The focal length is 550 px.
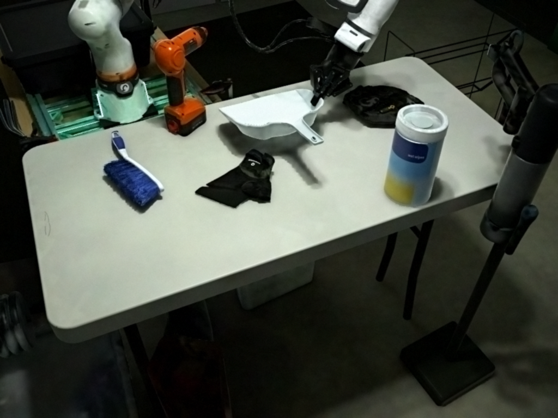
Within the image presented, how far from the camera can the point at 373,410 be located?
1824 millimetres

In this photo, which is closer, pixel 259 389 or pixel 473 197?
pixel 473 197

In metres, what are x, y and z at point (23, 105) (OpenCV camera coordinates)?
(-0.835, -0.338, 1.792)

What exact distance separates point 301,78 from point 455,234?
4.629ft

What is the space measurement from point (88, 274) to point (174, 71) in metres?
0.529

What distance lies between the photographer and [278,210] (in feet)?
4.138

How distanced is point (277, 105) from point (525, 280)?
53.81 inches

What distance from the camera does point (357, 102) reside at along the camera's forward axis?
1519mm

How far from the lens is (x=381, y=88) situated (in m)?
1.581

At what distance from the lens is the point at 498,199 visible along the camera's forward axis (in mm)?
1250

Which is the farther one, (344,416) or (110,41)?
(344,416)

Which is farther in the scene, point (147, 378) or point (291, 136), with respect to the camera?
point (147, 378)

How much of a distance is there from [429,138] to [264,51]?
518mm

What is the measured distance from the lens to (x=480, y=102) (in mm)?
3097

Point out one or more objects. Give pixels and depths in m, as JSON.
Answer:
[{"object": "orange drill", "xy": [179, 114], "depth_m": 1.412}, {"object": "wipes canister", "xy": [414, 172], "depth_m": 1.196}, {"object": "vacuum cleaner", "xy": [446, 348], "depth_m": 1.922}, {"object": "white dustpan", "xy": [281, 109], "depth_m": 1.447}]

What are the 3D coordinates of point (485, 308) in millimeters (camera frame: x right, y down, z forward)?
(796, 385, 2108)

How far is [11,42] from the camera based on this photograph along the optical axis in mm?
1725

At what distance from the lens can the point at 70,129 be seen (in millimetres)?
1643
